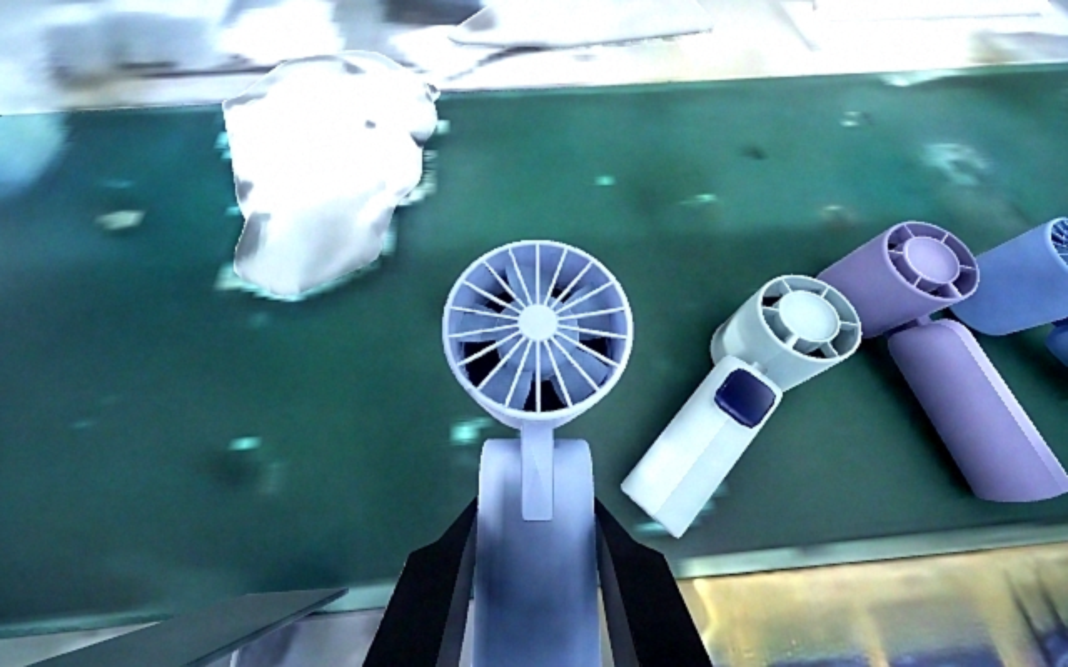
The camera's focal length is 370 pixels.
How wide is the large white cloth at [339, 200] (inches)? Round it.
Best guess: 6 inches.

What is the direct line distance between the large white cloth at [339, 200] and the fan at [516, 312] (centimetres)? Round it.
approx 23 centimetres

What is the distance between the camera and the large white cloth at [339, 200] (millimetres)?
It's roughly 271 millimetres from the lens.

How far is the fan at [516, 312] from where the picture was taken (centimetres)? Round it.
It's roughly 11 centimetres from the lens.

